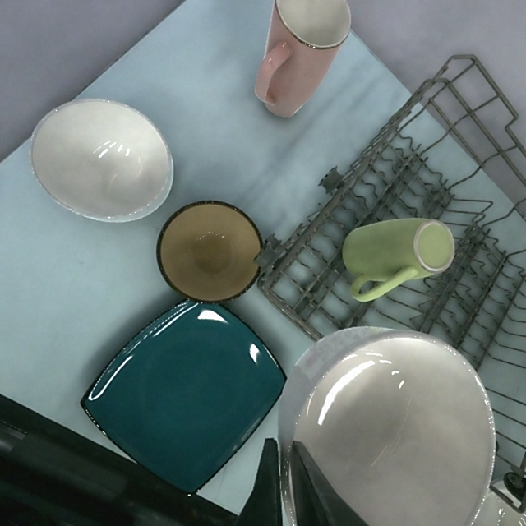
- Distance, please: fingertips to the white bowl seen at x=99, y=136. Report lengths in centimetres. Roughly is fine.
- Roughly 32 cm.
- Which way is the pink mug seen at x=301, y=60, left or right of the gripper jaws?
- Pretty sure it's right.
- sideways move needed to align with the teal square plate seen at x=203, y=362? Report lengths in centimetres. Roughly is fine.
- 9 cm left, approximately.
- For the yellow-green mug seen at x=428, y=247, what's the left/right correction for the gripper? Report lengths in centimetres. Roughly is fine.
- Close to 17 cm right.
- Verify: TCP axis passes within 3 cm of the grey wire dish rack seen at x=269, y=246. Answer yes or no.
- No
- From the wrist camera, does the brown bowl seen at x=192, y=259 show up left or right of the gripper?
- Left, I think.
- Give the up/down error between the gripper's forward axis and the brown bowl seen at x=192, y=259, measured in the wrist camera view. Report lengths in centimetres. Roughly is fine.
- Moving 2 cm up aligns it.
